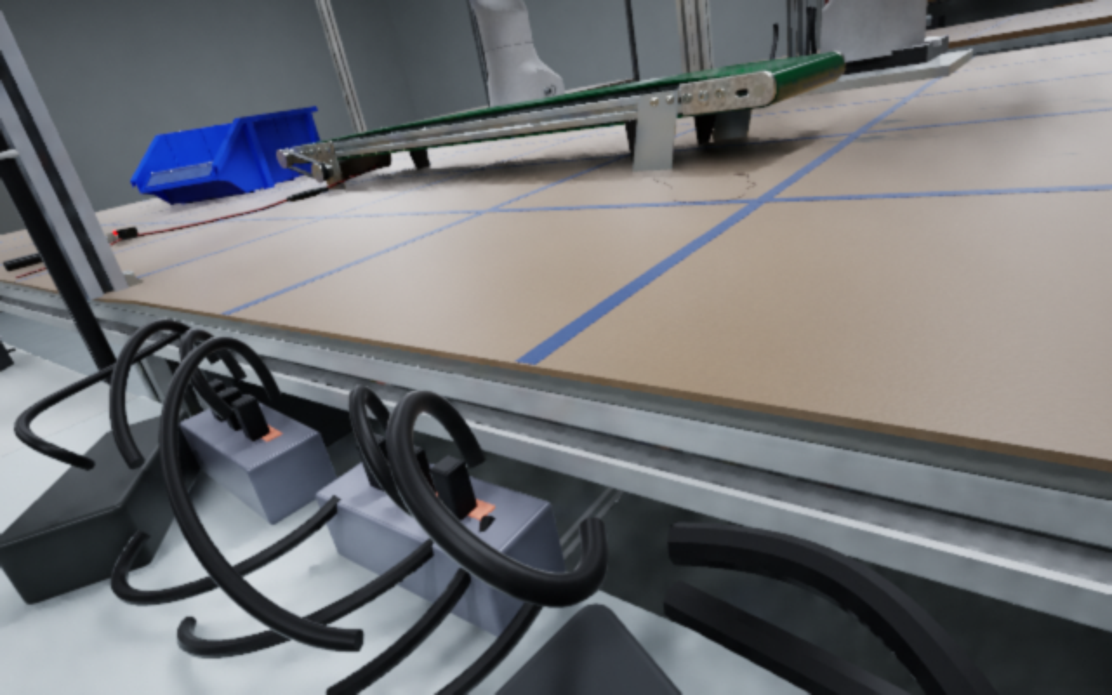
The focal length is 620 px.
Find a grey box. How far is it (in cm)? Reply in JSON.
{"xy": [259, 459], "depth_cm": 29.7}
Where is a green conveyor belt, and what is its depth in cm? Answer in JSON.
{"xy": [760, 87], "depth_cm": 48.2}
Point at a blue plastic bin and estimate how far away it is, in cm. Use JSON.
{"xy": [233, 145], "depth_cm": 113.6}
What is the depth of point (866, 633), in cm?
85.1
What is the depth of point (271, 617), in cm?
16.3
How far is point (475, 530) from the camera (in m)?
0.22
